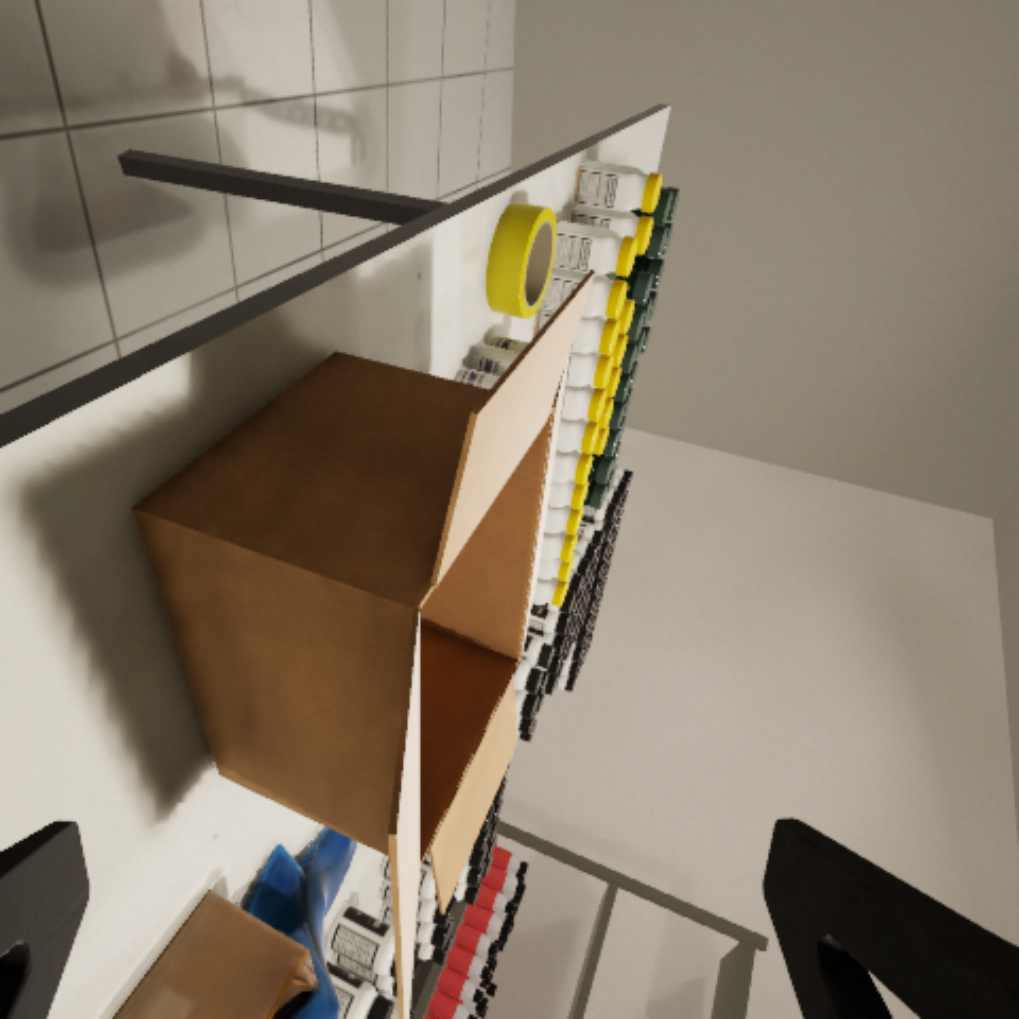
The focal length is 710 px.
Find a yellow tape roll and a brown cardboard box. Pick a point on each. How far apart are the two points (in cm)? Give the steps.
Yellow tape roll: pixel (510, 272), depth ≈ 67.7 cm
Brown cardboard box: pixel (311, 701), depth ≈ 37.7 cm
Gap across the image ≈ 35.0 cm
Depth gap = 67.7 − 37.7 = 30.0 cm
Total distance = √(gap across the image² + depth gap²) = √(35.0² + 30.0²) = 46.1 cm
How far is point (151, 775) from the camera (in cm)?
41.8
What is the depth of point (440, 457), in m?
0.381
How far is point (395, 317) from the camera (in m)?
0.541
